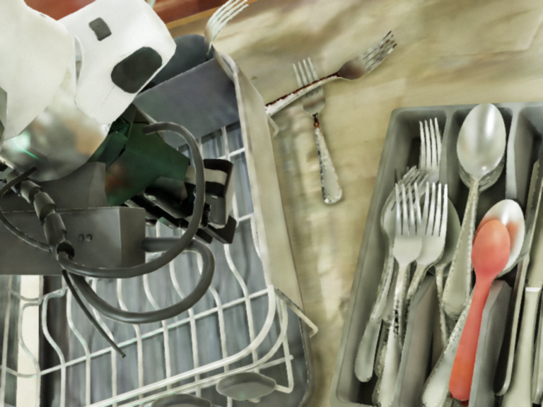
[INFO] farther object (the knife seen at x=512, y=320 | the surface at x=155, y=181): knife seen at x=512, y=320
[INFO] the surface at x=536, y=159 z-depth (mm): 764
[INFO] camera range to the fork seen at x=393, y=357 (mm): 709
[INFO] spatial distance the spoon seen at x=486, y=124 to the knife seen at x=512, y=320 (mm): 190
